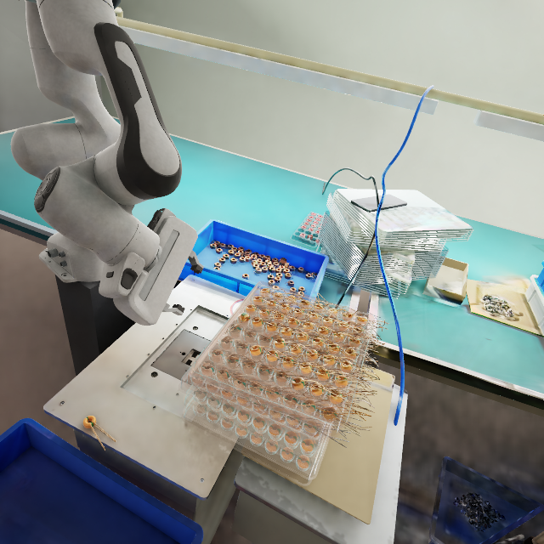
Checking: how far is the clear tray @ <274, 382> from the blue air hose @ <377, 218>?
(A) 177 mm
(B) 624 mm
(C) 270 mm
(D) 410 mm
B

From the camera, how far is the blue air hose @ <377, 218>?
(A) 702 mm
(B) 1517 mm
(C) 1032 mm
C

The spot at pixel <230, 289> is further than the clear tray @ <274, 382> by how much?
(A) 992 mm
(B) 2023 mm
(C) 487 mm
C

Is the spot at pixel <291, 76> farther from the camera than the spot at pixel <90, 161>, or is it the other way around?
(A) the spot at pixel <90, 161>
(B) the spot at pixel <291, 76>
B

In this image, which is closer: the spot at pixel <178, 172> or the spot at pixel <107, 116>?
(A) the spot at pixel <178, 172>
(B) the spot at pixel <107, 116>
A

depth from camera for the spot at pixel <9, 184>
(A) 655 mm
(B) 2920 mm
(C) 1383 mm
C

